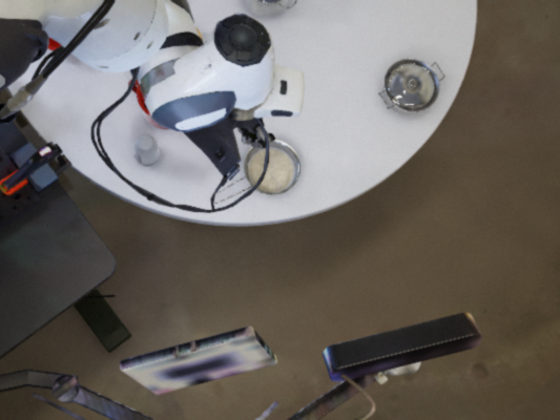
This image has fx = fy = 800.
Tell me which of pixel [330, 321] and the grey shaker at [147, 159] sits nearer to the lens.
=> The grey shaker at [147, 159]
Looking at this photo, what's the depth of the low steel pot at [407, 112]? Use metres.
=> 1.43 meters
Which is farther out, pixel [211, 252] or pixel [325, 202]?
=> Pixel [211, 252]
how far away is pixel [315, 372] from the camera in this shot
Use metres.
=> 2.06 meters
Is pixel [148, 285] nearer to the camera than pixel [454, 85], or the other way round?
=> Pixel [454, 85]
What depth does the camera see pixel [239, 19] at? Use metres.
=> 0.97 meters
